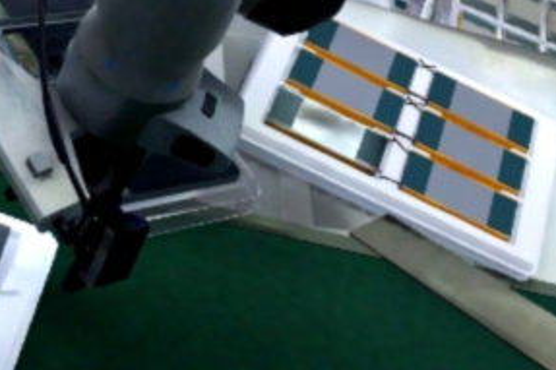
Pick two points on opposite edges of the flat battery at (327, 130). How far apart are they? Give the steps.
Real size ≈ 11.7 cm
Opposite edges: (273, 104), (381, 157)
Size in the image = √((381 − 273)² + (157 − 104)²) = 120 px
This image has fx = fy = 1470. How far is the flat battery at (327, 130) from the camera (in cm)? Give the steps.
Distance from the camera = focal length × real size ÷ size in the image = 1470 × 11.7 ÷ 120 = 143.3 cm
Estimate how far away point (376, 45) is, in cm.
156.9
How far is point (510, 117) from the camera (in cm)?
157.3
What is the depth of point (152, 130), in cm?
97.8
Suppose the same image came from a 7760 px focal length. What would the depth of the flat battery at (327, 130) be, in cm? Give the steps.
Distance from the camera = focal length × real size ÷ size in the image = 7760 × 11.7 ÷ 120 = 756.6 cm
